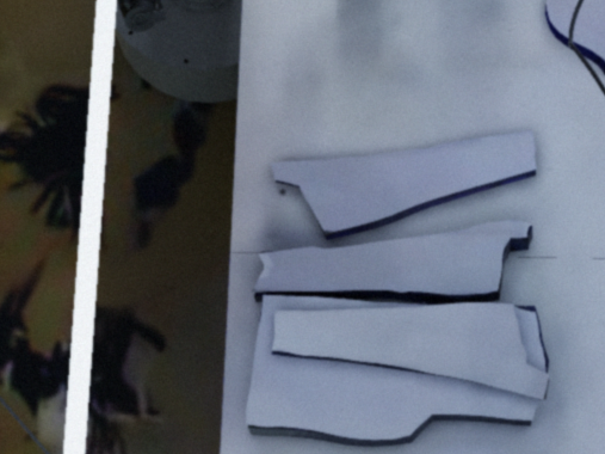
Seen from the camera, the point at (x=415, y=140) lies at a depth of 4.55 m.
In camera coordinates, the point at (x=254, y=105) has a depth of 4.60 m.
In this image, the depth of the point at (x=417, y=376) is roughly 4.31 m.
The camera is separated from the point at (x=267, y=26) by 4.65 m.
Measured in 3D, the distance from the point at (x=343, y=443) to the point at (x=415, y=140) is 0.68 m.
